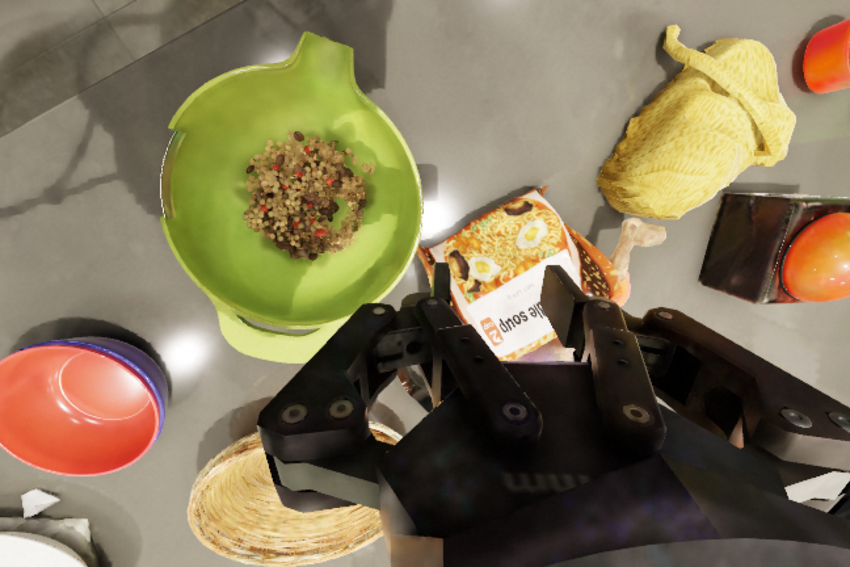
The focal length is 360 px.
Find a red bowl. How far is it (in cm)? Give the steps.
Location: (67, 394)
Opposite edges: (68, 345), (68, 476)
Span in the image = 476 - 345 = 131 px
Actual span ≈ 12.3 cm
Depth = focal length × actual span / span in the image = 360 × 12.3 / 131 = 33.8 cm
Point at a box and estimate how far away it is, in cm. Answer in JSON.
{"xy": [816, 252], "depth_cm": 33.2}
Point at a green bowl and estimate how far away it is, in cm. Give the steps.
Location: (231, 137)
Opposite edges: (181, 265), (403, 138)
Span in the image = √((403 - 181)² + (265 - 138)²) = 256 px
Actual span ≈ 19.3 cm
Depth = focal length × actual span / span in the image = 360 × 19.3 / 256 = 27.1 cm
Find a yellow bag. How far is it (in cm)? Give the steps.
Location: (678, 163)
Opposite edges: (667, 218), (750, 39)
Span in the image = √((750 - 667)² + (218 - 39)²) = 197 px
Actual span ≈ 17.3 cm
Depth = focal length × actual span / span in the image = 360 × 17.3 / 197 = 31.6 cm
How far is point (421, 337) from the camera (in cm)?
12.5
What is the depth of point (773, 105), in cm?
31.9
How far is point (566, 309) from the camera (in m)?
0.143
